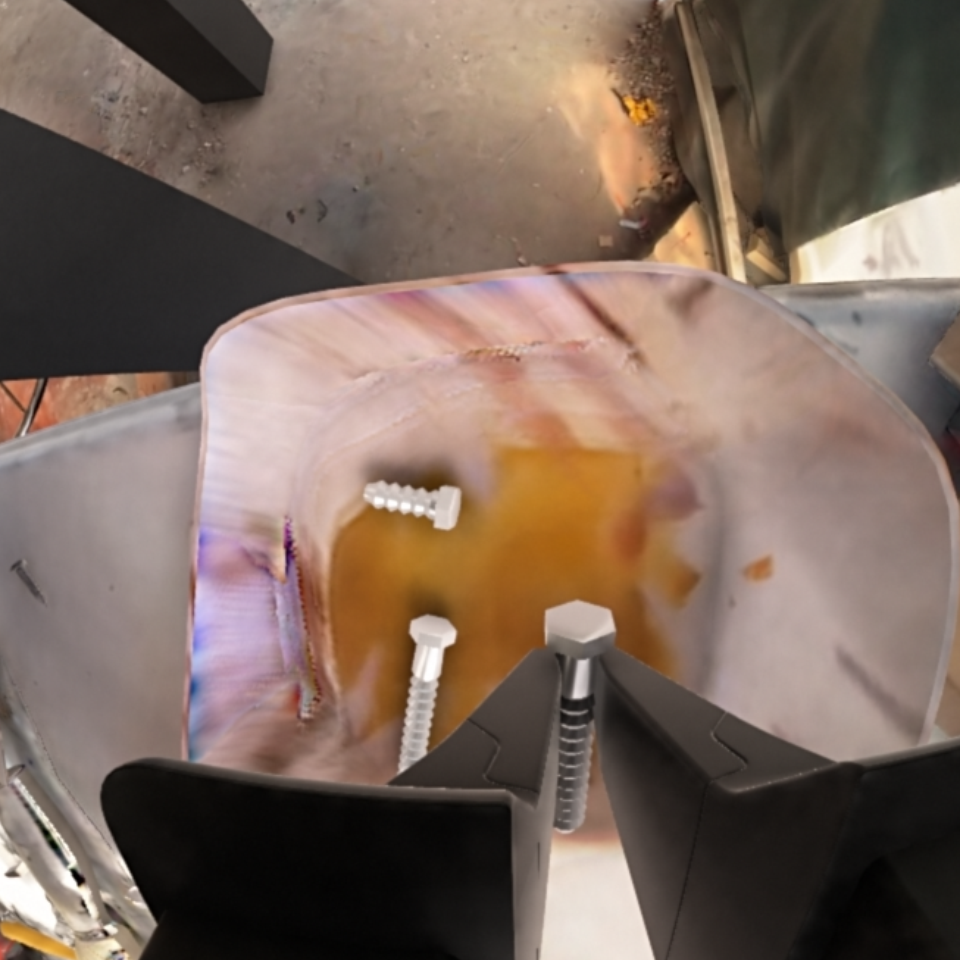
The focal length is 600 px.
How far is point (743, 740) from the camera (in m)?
0.062
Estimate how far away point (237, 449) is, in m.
0.126
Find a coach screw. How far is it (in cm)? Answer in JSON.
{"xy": [437, 631], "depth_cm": 14.4}
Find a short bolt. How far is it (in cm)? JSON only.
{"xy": [438, 504], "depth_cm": 13.7}
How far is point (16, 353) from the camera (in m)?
0.239
